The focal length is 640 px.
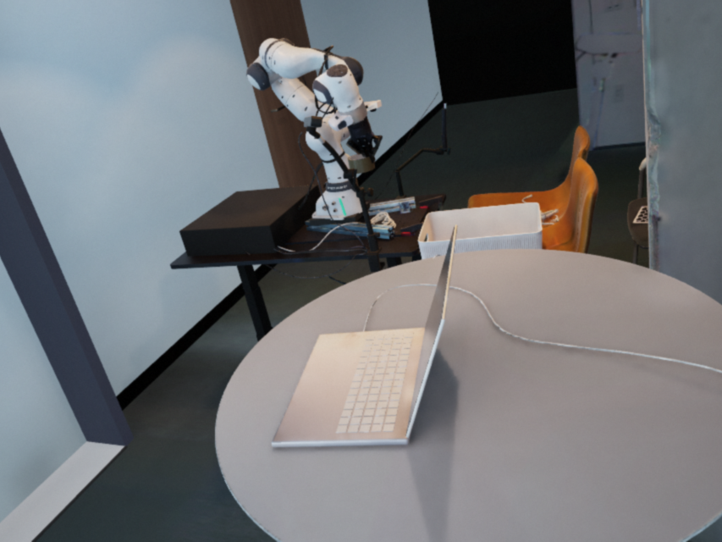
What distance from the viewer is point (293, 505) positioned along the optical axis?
34.28 inches

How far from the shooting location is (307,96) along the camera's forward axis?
7.987 feet

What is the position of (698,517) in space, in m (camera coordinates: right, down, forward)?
(0.384, 0.280, 0.735)

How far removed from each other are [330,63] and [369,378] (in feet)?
4.671

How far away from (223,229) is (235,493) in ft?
5.793

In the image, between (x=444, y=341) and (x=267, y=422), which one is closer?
(x=267, y=422)

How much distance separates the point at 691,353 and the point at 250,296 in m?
2.185

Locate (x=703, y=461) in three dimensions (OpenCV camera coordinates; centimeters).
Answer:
(42.7, 23.7, 80.5)

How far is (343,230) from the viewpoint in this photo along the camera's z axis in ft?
8.332

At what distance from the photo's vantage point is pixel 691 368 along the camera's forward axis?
3.169 ft

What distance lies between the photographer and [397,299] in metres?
1.341

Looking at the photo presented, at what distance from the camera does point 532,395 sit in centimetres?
98.0

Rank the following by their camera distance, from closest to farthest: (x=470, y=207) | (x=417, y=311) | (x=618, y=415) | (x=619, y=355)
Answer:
1. (x=618, y=415)
2. (x=619, y=355)
3. (x=417, y=311)
4. (x=470, y=207)

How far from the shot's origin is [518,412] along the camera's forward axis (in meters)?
0.951

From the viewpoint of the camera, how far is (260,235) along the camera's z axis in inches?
99.20

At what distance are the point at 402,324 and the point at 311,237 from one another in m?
1.392

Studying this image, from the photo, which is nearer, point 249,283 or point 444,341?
point 444,341
